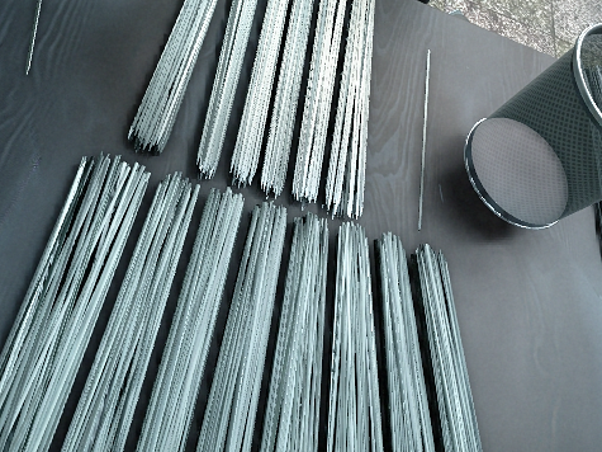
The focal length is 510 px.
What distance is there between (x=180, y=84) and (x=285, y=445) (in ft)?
1.214

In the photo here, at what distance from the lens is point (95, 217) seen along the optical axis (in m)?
0.460

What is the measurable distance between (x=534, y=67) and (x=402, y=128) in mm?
283

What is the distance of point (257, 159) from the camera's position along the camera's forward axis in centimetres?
54.3

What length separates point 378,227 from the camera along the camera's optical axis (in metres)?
0.582

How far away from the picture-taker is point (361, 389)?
490mm

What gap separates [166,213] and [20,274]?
0.134 metres

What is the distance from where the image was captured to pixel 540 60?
0.791 m

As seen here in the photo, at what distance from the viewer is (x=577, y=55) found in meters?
0.462

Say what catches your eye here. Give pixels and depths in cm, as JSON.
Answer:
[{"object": "silver mesh container", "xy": [543, 172], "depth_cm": 51.6}]

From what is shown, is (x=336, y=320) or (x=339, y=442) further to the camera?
(x=336, y=320)

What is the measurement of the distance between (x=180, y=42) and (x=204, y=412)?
381 mm

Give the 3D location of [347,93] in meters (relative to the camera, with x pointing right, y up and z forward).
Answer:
(0.056, 0.158, 0.615)

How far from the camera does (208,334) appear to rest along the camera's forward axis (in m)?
0.461

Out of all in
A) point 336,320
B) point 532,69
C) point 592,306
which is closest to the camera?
point 336,320

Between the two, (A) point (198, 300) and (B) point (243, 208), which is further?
(B) point (243, 208)

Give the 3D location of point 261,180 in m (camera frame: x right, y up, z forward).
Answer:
(-0.041, 0.047, 0.535)

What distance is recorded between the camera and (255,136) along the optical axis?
1.801 feet
